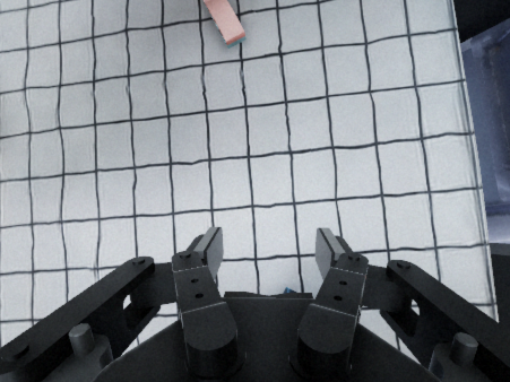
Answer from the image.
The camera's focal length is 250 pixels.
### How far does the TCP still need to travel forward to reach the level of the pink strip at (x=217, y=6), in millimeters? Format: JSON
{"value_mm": 148}

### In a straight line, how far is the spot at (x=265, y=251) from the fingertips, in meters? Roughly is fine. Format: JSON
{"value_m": 0.07}

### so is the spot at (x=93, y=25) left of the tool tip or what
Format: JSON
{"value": true}

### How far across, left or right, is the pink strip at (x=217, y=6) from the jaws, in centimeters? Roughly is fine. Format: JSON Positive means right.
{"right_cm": -5}

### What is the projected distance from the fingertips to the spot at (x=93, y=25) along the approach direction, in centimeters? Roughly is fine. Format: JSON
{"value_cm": 16}

